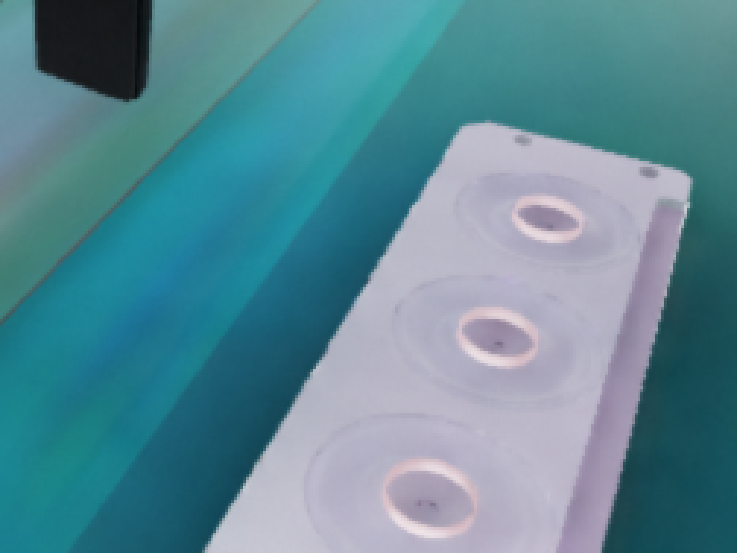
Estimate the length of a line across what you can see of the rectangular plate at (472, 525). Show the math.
Physical size ≈ 7.6 cm
Edge pixels: (304, 384), (622, 462)
Apparent size = √((622 - 304)² + (462 - 384)²) = 327 px
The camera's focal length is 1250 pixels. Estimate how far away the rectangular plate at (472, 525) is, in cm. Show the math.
Depth = focal length × physical size / apparent size = 1250 × 7.6 / 327 = 29.1 cm
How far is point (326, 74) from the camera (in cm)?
46.8
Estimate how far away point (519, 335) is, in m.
0.325
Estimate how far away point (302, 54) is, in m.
0.482
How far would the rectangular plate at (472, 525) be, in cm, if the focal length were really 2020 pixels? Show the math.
Depth = focal length × physical size / apparent size = 2020 × 7.6 / 327 = 46.9 cm
